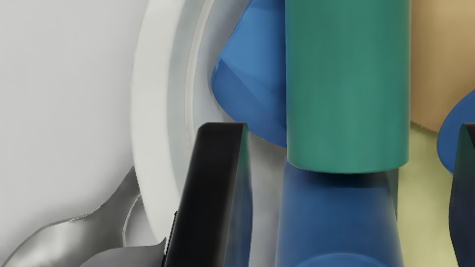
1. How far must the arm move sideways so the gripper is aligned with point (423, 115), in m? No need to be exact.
Around 0.02 metres to the right.
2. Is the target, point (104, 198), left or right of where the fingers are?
Left for point (104, 198).
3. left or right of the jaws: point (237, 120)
Confirmed: left.
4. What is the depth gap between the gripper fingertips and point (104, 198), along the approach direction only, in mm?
72 millimetres from the fingertips.
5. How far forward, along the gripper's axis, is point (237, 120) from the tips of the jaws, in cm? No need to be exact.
Roughly 6 centimetres.
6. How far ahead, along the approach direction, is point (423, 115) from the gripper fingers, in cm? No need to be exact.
Roughly 6 centimetres ahead of the tips.
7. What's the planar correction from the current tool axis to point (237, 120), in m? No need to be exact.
The gripper should go 0.02 metres to the left and 0.03 metres down.
